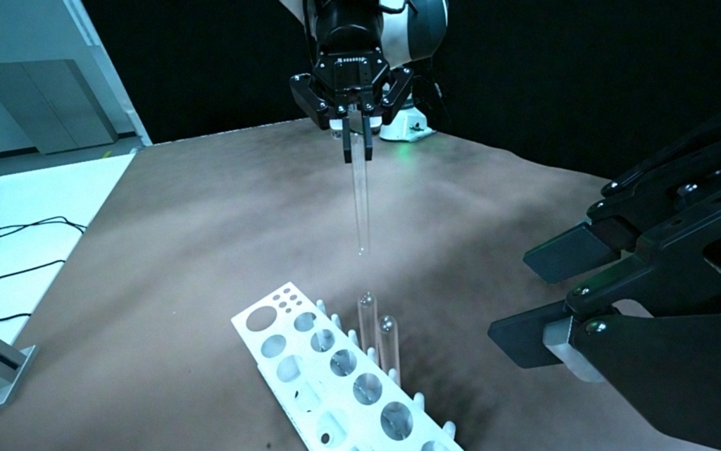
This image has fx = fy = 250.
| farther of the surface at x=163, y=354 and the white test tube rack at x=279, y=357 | The surface at x=163, y=354. |
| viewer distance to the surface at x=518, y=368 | 29.5 centimeters. |
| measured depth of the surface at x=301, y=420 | 18.5 centimeters. |
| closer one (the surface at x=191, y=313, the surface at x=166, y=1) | The surface at x=191, y=313. |
